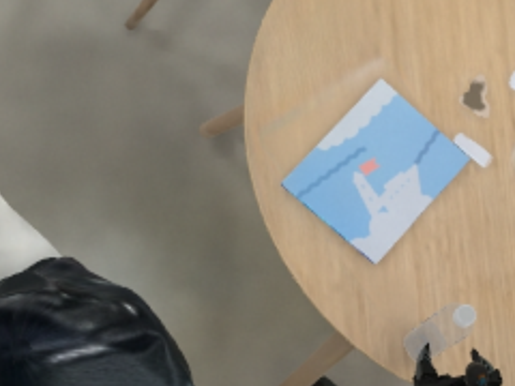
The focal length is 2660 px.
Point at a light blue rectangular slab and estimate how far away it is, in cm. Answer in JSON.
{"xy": [400, 157], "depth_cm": 444.8}
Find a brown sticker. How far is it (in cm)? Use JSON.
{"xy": [473, 95], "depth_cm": 453.6}
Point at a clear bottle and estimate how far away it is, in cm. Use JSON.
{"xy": [432, 331], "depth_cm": 422.1}
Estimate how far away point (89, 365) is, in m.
4.307
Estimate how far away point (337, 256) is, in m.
4.358
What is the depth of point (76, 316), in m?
4.313
